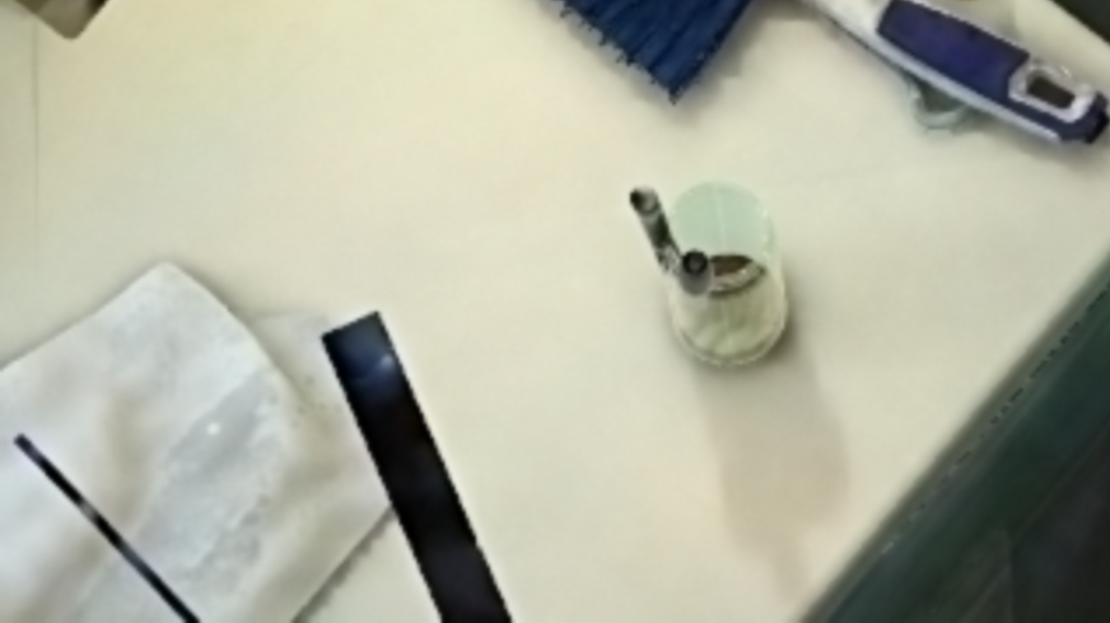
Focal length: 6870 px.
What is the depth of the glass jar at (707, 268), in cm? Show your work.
Actual size ≈ 4.7 cm
Edges: (665, 284), (776, 244)
Apparent size = √((776 - 665)² + (284 - 244)²) = 118 px
Depth = focal length · actual size / apparent size = 6870 · 4.7 / 118 = 273.6 cm
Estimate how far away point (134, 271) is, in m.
2.75
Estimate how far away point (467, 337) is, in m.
2.74
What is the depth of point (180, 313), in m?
2.73
